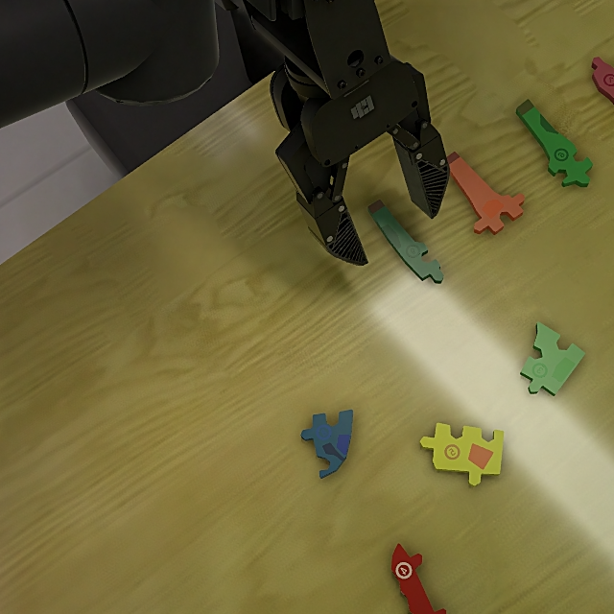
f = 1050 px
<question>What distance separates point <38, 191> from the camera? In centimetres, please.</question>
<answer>168</answer>
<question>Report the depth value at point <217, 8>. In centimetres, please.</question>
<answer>146</answer>
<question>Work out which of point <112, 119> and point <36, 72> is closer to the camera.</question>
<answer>point <36, 72></answer>
